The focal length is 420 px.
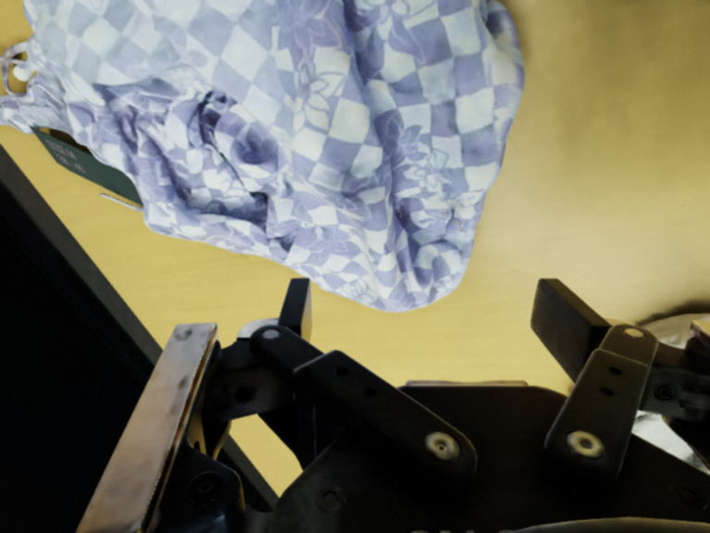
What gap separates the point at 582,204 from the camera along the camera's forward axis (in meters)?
0.241

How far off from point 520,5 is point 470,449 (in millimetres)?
203

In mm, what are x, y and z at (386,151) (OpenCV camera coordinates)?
(14, -51, 183)

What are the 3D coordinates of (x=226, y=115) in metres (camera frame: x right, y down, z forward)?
(-0.071, -0.083, 0.229)

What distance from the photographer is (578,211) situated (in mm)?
244

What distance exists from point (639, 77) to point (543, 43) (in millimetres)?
48

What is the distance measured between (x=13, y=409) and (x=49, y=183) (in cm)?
160.7

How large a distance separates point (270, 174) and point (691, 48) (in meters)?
0.208

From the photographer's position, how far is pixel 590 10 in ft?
0.616

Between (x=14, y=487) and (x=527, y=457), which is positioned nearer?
(x=527, y=457)

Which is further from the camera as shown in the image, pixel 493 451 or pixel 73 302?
pixel 73 302

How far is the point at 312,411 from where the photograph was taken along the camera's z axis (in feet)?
0.309

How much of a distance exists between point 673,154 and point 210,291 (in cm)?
35.0

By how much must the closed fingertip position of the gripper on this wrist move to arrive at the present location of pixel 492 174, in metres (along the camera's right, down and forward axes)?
(0.033, -0.048, 0.008)

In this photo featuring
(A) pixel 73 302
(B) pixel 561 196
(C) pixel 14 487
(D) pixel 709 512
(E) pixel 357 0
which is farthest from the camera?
(A) pixel 73 302

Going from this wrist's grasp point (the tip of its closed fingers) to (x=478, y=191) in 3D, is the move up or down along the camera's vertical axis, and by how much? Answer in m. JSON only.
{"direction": "up", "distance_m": 0.042}

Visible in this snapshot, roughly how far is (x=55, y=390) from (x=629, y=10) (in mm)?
2029

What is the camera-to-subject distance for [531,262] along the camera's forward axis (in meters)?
0.272

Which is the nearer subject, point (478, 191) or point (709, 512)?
point (709, 512)

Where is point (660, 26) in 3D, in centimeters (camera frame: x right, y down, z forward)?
(13.5, -10.6, 18.4)

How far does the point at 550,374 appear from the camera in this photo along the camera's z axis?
32.7cm

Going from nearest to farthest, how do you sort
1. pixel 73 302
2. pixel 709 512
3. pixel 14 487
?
pixel 709 512 → pixel 14 487 → pixel 73 302

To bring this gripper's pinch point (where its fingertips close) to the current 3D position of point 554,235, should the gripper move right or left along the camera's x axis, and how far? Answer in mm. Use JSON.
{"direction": "right", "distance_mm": 96}

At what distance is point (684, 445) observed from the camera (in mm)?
277

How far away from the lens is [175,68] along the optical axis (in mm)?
195

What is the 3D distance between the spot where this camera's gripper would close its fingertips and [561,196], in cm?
12.5

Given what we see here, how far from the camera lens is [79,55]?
193 millimetres
